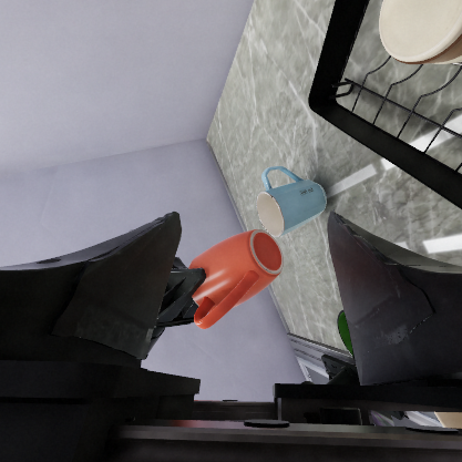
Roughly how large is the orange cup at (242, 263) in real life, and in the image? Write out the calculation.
Physical span ≈ 12.2 cm
Endpoints: (193, 298), (276, 240)
Span in the image = sqrt((276 - 193)^2 + (298 - 240)^2) = 101 px
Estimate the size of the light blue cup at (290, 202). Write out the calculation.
Physical span ≈ 11.6 cm
Endpoints: (272, 166), (302, 225)
Span in the image = sqrt((302 - 272)^2 + (225 - 166)^2) = 66 px
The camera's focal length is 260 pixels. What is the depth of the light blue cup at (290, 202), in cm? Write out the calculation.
Distance = focal length * physical span / span in the image = 260 * 11.6 / 66 = 45.7 cm
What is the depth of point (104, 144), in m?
0.726
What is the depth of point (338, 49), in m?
0.299
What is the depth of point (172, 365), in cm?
68.4
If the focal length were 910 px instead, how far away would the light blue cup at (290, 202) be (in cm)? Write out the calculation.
Distance = focal length * physical span / span in the image = 910 * 11.6 / 66 = 159.9 cm
